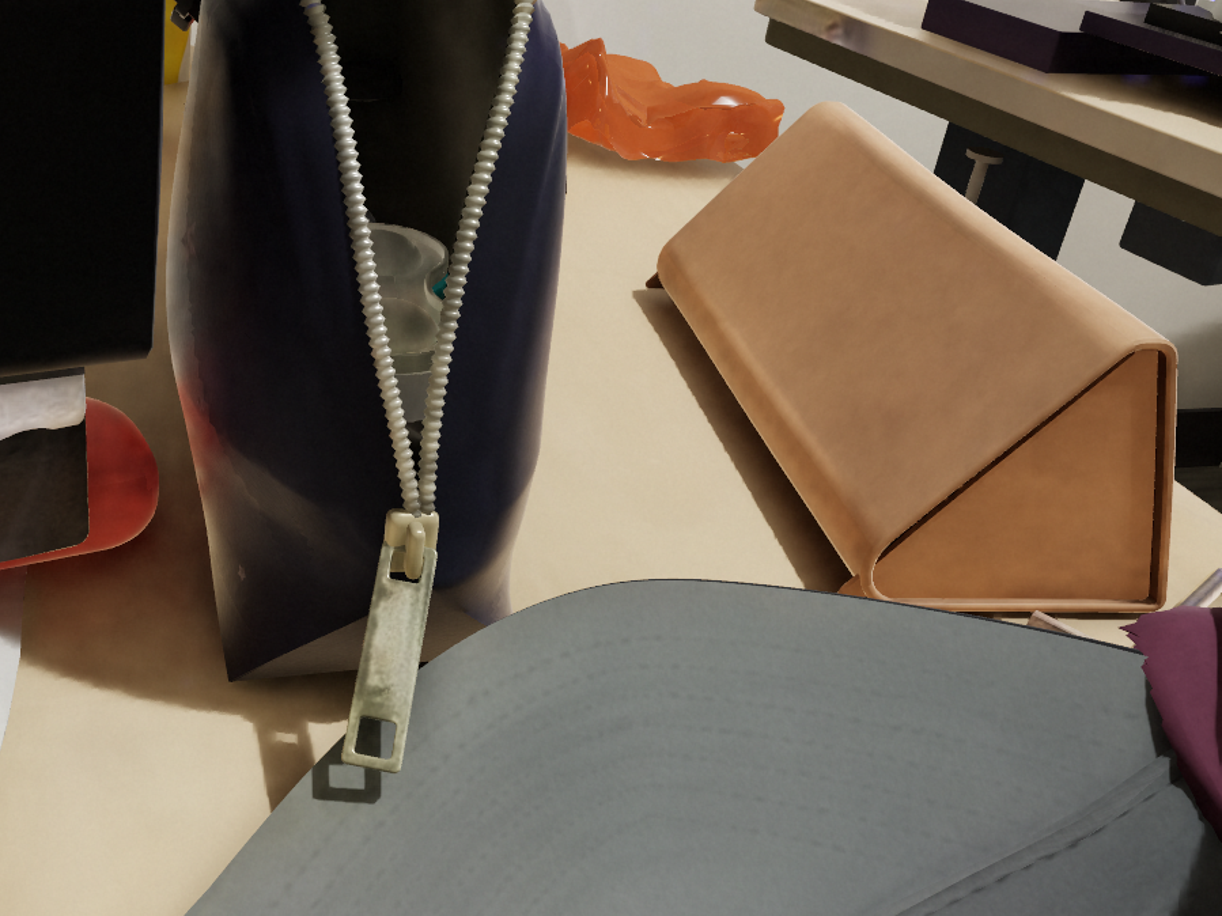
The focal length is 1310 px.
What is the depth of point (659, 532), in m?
0.282
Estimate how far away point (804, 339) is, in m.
0.316
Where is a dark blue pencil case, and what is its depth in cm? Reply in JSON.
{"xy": [393, 583], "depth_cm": 19.5}
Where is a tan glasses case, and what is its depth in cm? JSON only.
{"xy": [960, 436], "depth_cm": 25.9}
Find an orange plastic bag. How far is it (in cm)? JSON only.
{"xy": [669, 114], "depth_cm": 52.3}
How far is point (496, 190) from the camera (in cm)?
18.6
